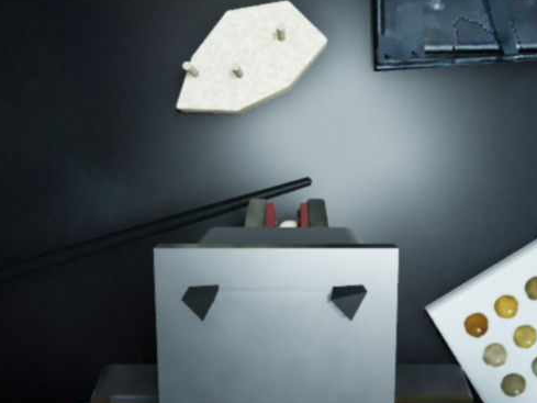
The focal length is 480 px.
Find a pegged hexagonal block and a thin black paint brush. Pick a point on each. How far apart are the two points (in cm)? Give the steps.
Pegged hexagonal block: pixel (261, 68), depth ≈ 18.1 cm
Thin black paint brush: pixel (56, 255), depth ≈ 18.8 cm
Gap in the image plane ≈ 10.9 cm
Depth gap = 18.8 - 18.1 = 0.7 cm
Distance = √(gap in the image plane² + depth gap²) = √(10.9² + 0.7²) = 10.9 cm
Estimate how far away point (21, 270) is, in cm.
18.8
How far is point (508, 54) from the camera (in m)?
0.18
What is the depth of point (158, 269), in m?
0.05
